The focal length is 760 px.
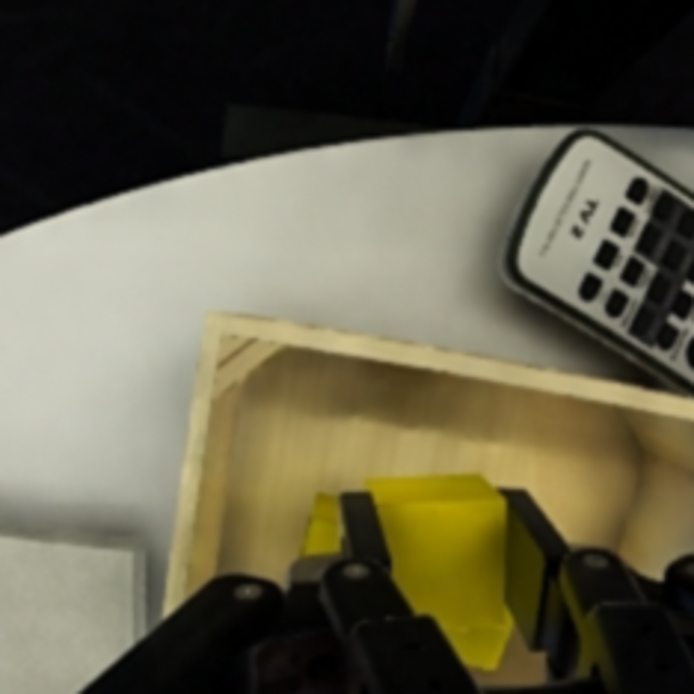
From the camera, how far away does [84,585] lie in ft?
0.68

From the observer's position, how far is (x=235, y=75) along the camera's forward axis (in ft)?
3.14

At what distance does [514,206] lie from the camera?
0.717 ft

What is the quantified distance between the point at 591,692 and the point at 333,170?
164mm

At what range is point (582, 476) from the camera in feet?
0.71

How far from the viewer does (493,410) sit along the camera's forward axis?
8.54 inches

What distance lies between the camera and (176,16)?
954 millimetres

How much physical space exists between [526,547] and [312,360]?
0.303 feet

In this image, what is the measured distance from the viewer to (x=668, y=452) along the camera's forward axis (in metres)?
0.20

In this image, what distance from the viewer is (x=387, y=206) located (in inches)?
8.61

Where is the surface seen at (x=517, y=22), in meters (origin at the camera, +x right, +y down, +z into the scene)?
(0.119, -0.226, 0.486)

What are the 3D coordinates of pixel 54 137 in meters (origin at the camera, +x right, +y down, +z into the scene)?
(-0.392, -0.296, 0.959)

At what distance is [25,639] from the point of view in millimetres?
209

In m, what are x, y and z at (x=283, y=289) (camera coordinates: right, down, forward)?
(-0.018, -0.017, 0.219)
